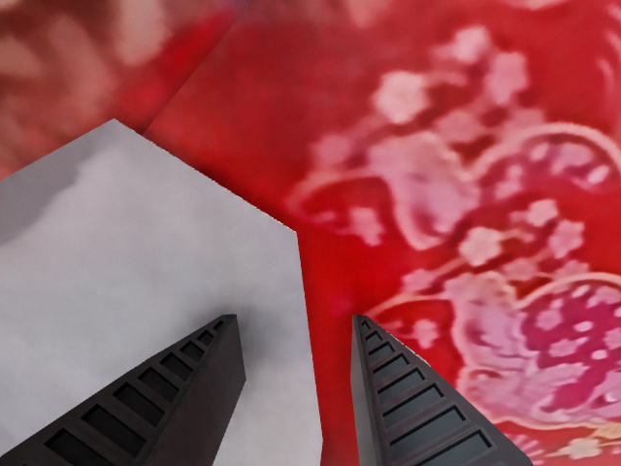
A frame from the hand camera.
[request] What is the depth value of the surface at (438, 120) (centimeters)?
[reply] around 6.9 cm
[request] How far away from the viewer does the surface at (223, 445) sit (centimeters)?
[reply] around 10.8 cm
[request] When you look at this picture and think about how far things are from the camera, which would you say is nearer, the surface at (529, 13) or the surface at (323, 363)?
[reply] the surface at (529, 13)
